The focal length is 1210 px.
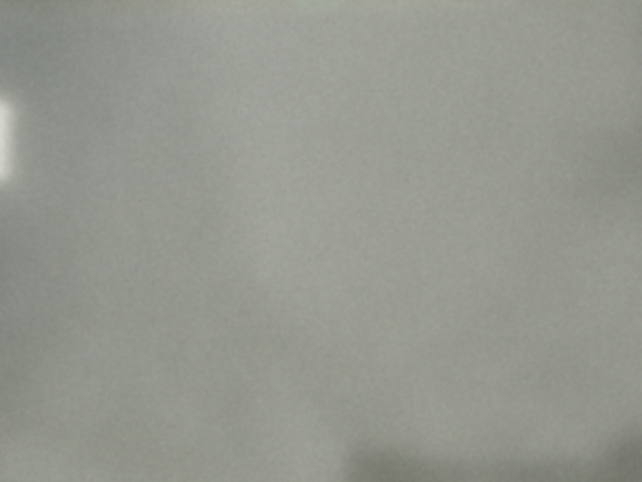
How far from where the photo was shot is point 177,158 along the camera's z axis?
17.8 cm

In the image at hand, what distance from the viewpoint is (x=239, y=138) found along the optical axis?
177 mm

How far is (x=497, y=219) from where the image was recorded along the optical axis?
0.577ft

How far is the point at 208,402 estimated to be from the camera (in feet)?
0.60

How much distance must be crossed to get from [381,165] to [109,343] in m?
0.05

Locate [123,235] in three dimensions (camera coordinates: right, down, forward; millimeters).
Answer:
(-29, -1, 180)

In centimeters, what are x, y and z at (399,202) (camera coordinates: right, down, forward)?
(1.2, -0.6, 17.6)

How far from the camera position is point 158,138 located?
0.18 metres

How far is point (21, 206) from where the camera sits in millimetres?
180

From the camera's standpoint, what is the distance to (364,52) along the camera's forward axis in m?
0.17

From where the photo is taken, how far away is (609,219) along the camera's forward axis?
17.5 centimetres

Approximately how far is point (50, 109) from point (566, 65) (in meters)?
0.07

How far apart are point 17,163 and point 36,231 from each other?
10 millimetres

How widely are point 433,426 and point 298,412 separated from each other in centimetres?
2.0

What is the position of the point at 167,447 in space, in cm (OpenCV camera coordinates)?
(-2.3, 3.1, 18.3)

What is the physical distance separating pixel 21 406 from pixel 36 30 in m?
0.06

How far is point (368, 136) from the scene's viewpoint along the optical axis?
0.17m

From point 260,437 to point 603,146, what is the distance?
67 mm
